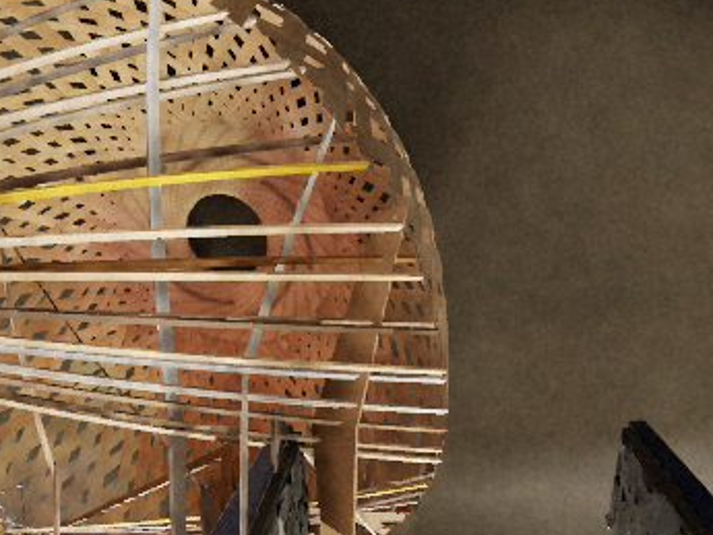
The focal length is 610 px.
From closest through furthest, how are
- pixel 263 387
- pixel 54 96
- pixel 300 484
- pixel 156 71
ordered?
pixel 156 71 → pixel 300 484 → pixel 54 96 → pixel 263 387

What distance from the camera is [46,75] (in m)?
0.07

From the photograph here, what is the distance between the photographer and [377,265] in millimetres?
102

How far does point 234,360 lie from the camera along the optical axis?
0.10 meters

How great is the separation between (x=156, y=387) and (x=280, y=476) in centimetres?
2.7

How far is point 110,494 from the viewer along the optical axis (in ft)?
0.81

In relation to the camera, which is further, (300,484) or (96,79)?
(96,79)

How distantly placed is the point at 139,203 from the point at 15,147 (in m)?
0.06

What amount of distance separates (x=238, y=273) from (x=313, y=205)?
0.15 meters

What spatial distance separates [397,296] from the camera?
22.0cm

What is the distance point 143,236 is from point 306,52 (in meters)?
0.04

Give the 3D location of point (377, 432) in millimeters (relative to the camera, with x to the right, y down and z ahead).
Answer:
(7, 62, 221)

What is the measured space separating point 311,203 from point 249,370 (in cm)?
14.5

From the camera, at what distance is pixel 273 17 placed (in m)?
0.15

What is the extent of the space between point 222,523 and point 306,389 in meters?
0.18

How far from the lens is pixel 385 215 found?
0.10 metres

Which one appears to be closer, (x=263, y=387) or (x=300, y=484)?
(x=300, y=484)

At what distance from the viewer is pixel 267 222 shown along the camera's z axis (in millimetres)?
249

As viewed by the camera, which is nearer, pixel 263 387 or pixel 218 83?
pixel 218 83

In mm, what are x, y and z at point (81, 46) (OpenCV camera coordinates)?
(-35, -28, 68)

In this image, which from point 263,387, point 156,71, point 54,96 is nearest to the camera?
point 156,71

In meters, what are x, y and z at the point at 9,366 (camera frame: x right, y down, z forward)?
(-0.052, 0.014, 0.080)

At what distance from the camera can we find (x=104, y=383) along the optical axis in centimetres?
8.8
